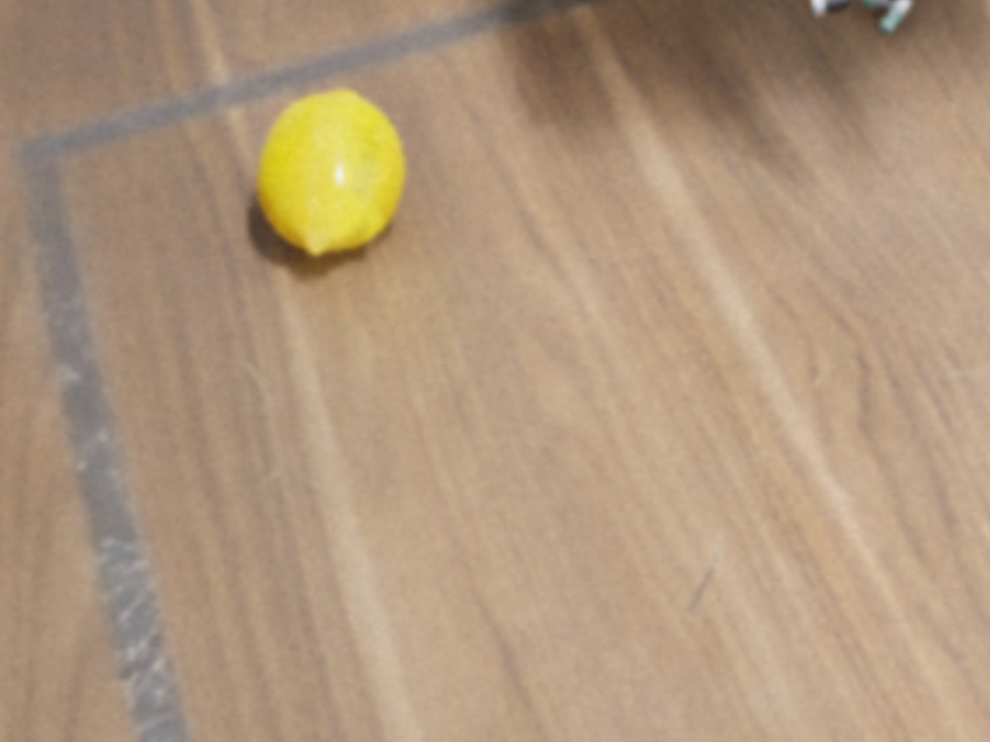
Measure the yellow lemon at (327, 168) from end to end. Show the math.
True size ≈ 6.8 cm
Edges: (294, 101), (364, 240)
Size in the image = √((364 - 294)² + (240 - 101)²) = 156 px
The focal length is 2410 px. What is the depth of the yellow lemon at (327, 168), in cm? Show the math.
Depth = focal length · true size / size in the image = 2410 · 6.8 / 156 = 105.1 cm
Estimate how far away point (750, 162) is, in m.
1.074
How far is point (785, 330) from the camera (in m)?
0.988
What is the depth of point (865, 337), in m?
0.981
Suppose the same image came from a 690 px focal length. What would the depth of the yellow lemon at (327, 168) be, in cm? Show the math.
Depth = focal length · true size / size in the image = 690 · 6.8 / 156 = 30.1 cm
